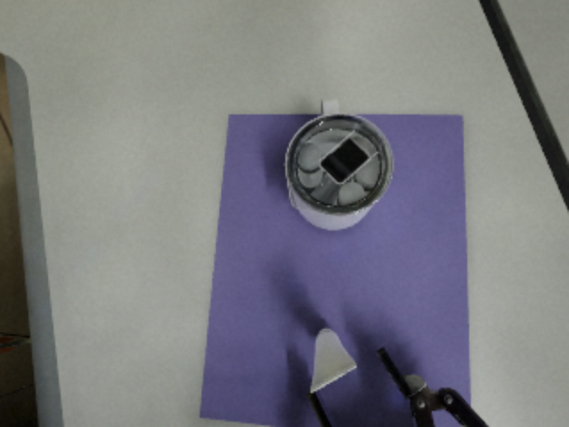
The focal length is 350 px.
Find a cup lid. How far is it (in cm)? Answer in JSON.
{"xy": [330, 147], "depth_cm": 29.2}
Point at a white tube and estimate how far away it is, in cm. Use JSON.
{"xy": [329, 363], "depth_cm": 23.5}
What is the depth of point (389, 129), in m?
0.38
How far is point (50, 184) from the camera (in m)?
0.42
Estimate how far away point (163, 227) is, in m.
0.40
